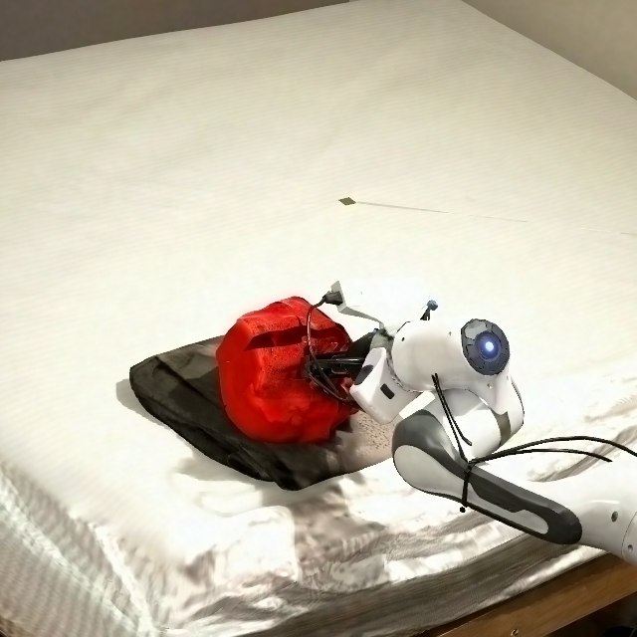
which is deeper the surface at (x=211, y=596) or the surface at (x=545, y=123)
Format: JSON -> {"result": "surface at (x=545, y=123)"}
From the camera, how far is the surface at (x=308, y=305)? Answer in feet. Format: JSON -> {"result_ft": 10.1}
Camera-to-surface at (x=386, y=626) range? Answer in feet. Format: JSON -> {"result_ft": 10.0}
What's the depth to the surface at (x=568, y=77)? Answer in feet. Format: JSON -> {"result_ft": 14.7}
6 feet: is the surface at (x=486, y=184) farther than that from the camera? Format: JSON -> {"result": true}
how far apart the surface at (x=568, y=77) and the surface at (x=486, y=184)
Answer in feet. Format: JSON -> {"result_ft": 2.0}
